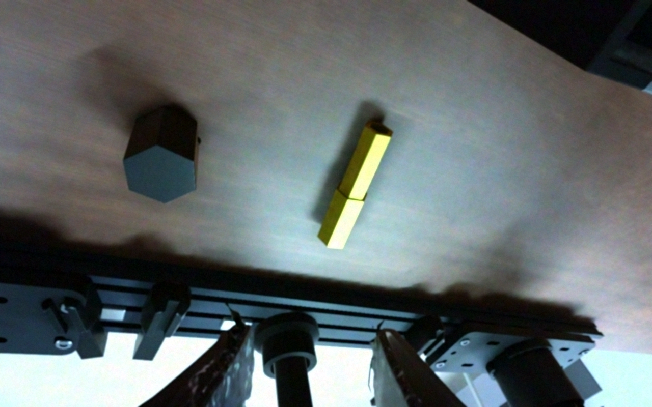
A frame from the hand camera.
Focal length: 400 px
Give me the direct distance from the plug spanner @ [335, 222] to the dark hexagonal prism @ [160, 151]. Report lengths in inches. 4.6 inches
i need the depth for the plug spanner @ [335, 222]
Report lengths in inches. 9.9 inches
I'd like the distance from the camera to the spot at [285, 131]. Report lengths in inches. 8.7 inches
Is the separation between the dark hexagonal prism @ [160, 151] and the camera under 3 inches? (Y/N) N
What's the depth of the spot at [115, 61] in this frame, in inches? 7.1 inches
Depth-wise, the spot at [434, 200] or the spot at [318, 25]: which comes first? the spot at [318, 25]
